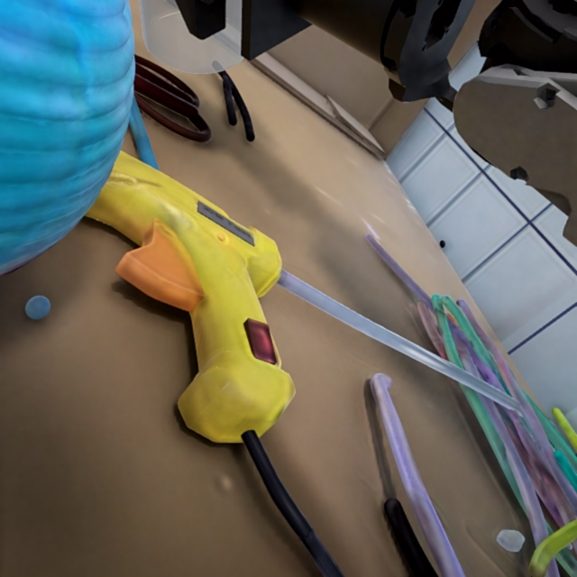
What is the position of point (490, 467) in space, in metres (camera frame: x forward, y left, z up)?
(0.269, -0.106, -0.093)

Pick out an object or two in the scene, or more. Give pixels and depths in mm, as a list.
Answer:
- curved lavender pipe cleaner (380, 393): 222 mm
- long mint pipe cleaner (489, 362): 329 mm
- yellow green bent strand (535, 564): 208 mm
- yellow hot glue gun (230, 383): 140 mm
- red handled scissors (173, 101): 312 mm
- black pipe cleaner (242, 108): 410 mm

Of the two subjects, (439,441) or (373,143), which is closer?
(439,441)

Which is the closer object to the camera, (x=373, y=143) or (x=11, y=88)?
(x=11, y=88)

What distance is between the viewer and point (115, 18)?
3.59 inches

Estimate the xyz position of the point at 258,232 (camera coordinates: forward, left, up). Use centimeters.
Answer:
(22.0, 1.3, 2.4)

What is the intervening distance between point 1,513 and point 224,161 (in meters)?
0.250

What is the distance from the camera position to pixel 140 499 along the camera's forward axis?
0.421 ft

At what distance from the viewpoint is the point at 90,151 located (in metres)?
0.093

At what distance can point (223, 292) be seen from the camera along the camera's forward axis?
17.3 cm

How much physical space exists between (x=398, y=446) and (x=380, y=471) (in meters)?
0.015

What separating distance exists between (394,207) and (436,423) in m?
0.326

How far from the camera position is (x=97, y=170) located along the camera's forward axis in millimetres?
100

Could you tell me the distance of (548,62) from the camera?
173mm

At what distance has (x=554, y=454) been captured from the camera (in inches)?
11.23

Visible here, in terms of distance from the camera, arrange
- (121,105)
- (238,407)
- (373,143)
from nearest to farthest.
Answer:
(121,105) < (238,407) < (373,143)

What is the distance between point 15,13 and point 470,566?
22.0cm

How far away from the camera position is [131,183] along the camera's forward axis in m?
0.184
